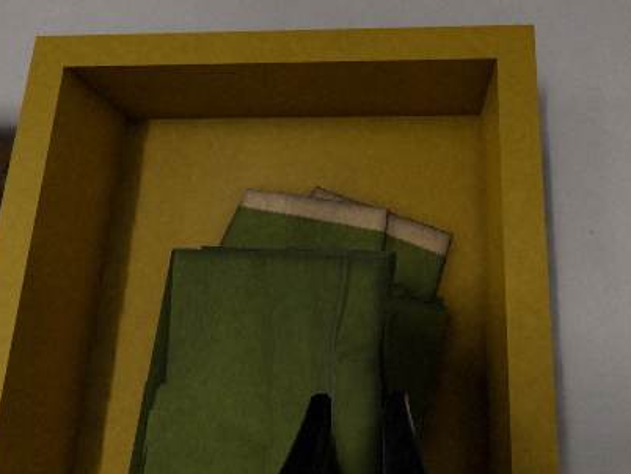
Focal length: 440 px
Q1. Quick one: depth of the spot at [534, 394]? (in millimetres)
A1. approx. 193 mm

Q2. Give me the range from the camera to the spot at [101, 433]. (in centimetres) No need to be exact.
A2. approx. 30 cm

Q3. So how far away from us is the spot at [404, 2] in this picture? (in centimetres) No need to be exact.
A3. approx. 34 cm

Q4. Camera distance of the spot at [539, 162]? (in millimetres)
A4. approx. 222 mm

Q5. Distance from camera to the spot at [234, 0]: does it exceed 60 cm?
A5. nope

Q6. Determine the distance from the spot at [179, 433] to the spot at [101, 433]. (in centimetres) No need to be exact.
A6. approx. 11 cm

